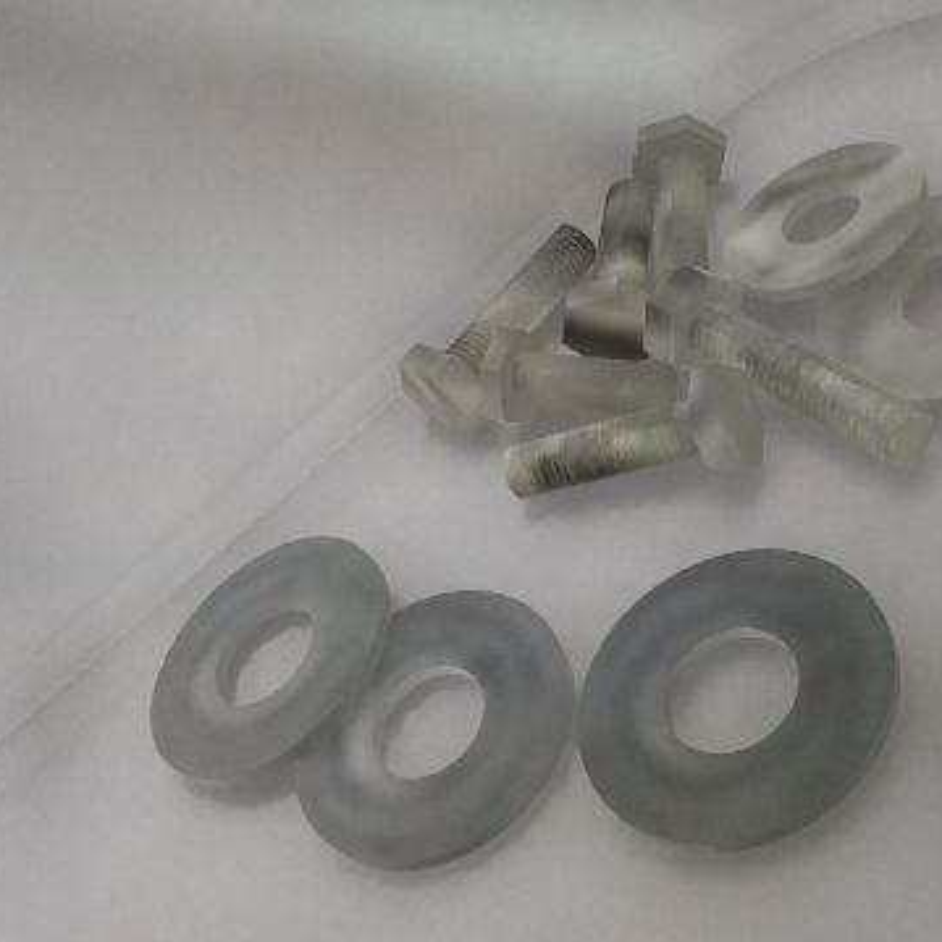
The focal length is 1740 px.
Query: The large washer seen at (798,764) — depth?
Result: Roughly 14.3 cm.
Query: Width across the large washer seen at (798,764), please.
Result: I'd estimate 2.9 cm.
